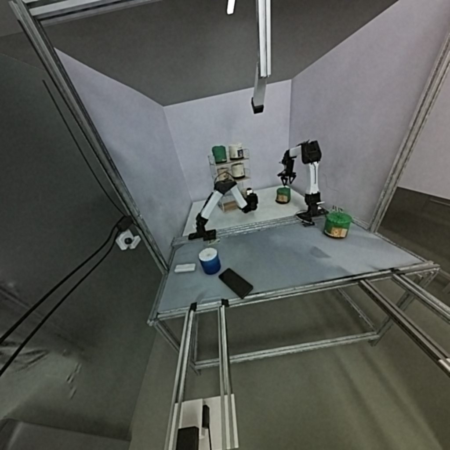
| object width the toilet roll near (209, 260) | 97 mm |
| far object the off-white cylinder near (237, 155) vs the phone | the off-white cylinder |
| the toilet roll near (209, 260) length | 137 mm |
| true distance the toilet roll near (209, 260) to the off-white cylinder near (237, 155) | 902 mm |
| less depth (the toilet roll near (209, 260) vs the green cylinder near (280, 199)) | the toilet roll |
